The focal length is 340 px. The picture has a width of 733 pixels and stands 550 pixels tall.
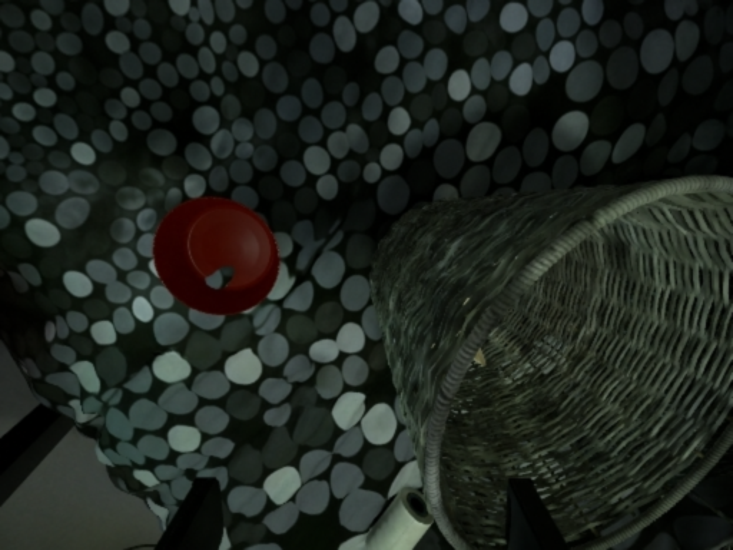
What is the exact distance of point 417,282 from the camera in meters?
0.253

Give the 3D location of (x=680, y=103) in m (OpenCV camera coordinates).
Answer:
(0.397, -0.216, 0.433)

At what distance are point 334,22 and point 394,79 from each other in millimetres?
80

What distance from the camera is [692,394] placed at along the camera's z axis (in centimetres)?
28.4

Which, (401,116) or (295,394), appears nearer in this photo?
(401,116)

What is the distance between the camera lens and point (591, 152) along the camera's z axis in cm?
44.0

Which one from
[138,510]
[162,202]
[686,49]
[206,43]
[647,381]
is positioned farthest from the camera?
[138,510]

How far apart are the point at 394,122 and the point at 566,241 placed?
289 millimetres

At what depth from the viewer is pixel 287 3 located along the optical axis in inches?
12.72

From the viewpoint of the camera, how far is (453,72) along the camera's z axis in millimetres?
380

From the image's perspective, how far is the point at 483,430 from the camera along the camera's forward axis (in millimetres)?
344

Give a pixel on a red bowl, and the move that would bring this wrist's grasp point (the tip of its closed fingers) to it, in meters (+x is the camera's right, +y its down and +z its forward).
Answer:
[225, 225], offset (-0.151, -0.121, 0.253)

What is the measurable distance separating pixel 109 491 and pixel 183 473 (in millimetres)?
1203

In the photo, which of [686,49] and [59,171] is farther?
[686,49]

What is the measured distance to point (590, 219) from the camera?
0.503 feet

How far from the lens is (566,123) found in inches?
16.53

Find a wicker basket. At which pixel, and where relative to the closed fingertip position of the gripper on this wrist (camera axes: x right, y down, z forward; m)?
[418, 292], offset (0.038, -0.055, 0.127)

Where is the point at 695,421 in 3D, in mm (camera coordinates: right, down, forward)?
(270, 120, 281)

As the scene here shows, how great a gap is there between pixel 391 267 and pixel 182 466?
15.05 inches
